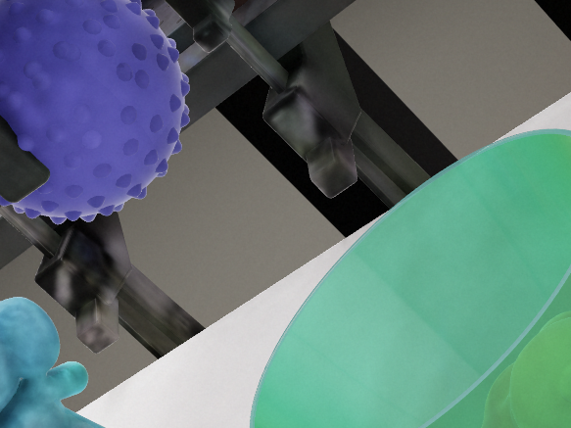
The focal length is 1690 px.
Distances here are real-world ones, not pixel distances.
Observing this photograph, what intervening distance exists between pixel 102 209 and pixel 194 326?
45.3 cm

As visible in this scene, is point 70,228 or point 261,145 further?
point 261,145

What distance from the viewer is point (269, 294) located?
89.7cm

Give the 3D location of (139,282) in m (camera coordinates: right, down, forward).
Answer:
(-0.087, 0.041, 1.003)

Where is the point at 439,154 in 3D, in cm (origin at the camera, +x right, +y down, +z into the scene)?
(10.4, -4.0, 114.1)

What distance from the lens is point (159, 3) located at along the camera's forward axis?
3.391ft

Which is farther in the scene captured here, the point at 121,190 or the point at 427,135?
the point at 427,135

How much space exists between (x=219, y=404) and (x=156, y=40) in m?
0.315

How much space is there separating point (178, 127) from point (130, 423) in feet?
1.193

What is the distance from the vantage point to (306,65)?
89.0cm

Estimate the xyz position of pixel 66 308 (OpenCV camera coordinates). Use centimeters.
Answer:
(-12.6, 5.4, 97.3)

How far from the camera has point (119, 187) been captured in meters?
0.563

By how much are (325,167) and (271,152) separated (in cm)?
23.3

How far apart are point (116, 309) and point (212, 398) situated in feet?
0.455

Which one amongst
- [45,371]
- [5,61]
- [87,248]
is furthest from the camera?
[87,248]

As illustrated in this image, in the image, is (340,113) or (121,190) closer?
(121,190)

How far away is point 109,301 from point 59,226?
2.29 inches

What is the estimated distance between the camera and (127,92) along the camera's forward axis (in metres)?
0.550

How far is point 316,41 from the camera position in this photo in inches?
35.99

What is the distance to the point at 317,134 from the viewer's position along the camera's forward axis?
878mm

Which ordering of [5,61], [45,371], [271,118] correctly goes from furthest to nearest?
[271,118], [45,371], [5,61]

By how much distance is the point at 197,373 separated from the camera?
891mm

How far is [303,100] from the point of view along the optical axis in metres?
0.868
